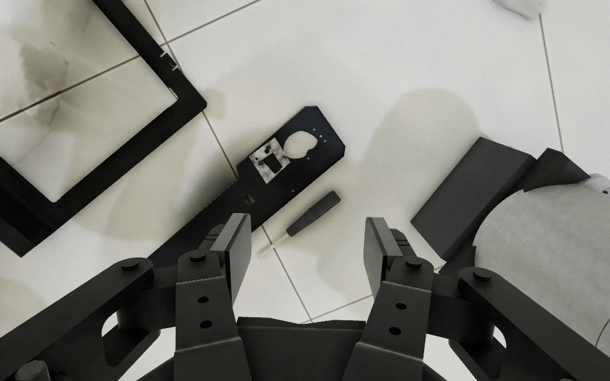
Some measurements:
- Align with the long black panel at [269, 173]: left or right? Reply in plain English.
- To grasp the long black panel at [269, 173], the jaws have to slide left.
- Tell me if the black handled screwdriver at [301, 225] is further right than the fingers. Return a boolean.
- false
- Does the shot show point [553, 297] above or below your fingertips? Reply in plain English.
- In the shot, point [553, 297] is below the fingertips.
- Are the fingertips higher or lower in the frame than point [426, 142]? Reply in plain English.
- The fingertips are lower in the frame.
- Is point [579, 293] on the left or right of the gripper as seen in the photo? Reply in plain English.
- Horizontally, point [579, 293] is offset from the gripper to the right.
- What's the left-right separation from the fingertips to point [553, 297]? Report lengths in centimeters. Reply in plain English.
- The horizontal offset in the image from the tool tip to point [553, 297] is 19.5 cm right.
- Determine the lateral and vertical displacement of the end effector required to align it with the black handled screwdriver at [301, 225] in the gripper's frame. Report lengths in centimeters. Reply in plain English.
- The sideways and vertical offset from the gripper's axis to the black handled screwdriver at [301, 225] is 1.4 cm left and 11.8 cm down.
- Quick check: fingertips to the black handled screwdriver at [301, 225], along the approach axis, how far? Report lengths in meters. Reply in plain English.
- In the pointing direction, the distance still to close between the jaws and the black handled screwdriver at [301, 225] is 0.286 m.
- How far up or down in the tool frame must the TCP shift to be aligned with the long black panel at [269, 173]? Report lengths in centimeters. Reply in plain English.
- In gripper coordinates, the vertical correction needed to align with the long black panel at [269, 173] is 5.1 cm down.
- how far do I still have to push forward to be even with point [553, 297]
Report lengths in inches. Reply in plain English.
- Projected onto the approach axis, the distance from the fingertips to point [553, 297] comes to 4.6 in.
